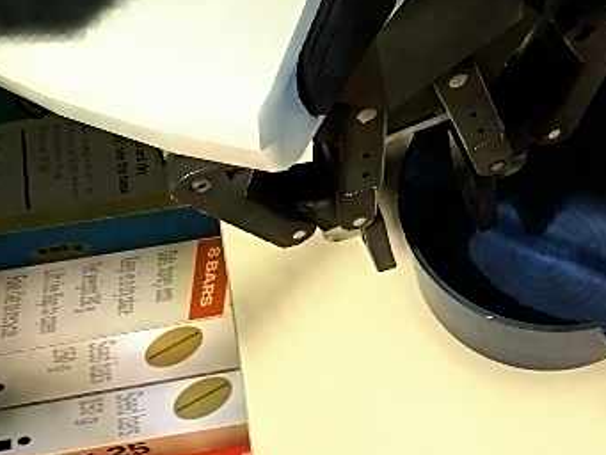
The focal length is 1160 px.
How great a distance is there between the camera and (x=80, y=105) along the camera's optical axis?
0.645 ft

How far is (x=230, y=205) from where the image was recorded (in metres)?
0.320

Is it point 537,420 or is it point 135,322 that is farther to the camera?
point 135,322

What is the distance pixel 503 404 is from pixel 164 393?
0.652 feet

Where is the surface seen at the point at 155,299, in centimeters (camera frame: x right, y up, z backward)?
(-7.3, -3.6, -58.2)

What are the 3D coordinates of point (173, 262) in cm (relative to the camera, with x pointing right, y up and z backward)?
(-6.5, -1.8, -59.2)

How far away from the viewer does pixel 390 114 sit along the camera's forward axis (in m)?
0.315

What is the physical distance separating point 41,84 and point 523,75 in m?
0.188

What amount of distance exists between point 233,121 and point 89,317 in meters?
0.414

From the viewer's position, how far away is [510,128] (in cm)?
34.5

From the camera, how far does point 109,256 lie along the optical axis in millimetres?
596

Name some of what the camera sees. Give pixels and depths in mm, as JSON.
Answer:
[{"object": "slim white carton", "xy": [151, 354], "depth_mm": 566}, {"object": "wide white carton", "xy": [191, 281], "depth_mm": 585}]

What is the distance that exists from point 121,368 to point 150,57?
39.5 centimetres

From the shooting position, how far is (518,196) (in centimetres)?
45.4

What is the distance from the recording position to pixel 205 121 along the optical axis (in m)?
0.184

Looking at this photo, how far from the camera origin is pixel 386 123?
0.318m
